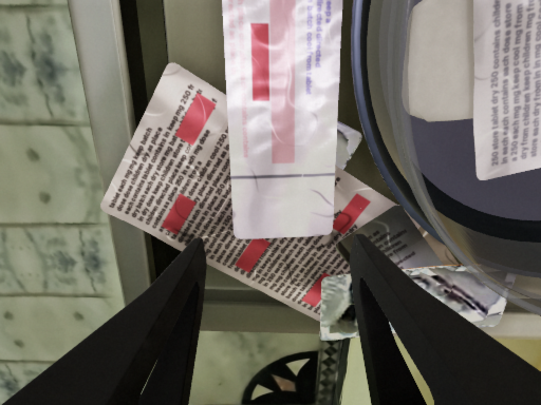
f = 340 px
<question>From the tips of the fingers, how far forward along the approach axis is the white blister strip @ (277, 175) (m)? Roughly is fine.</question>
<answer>0.03 metres.</answer>
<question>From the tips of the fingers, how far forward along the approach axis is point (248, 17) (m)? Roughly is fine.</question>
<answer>0.05 metres.</answer>
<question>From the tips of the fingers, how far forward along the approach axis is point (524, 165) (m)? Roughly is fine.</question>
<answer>0.02 metres.</answer>
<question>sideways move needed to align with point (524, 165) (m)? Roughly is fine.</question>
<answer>Right by 0.09 metres.</answer>
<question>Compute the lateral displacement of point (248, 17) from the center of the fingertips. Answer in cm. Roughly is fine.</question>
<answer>Left by 1 centimetre.</answer>
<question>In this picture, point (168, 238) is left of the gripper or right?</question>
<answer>Left.</answer>
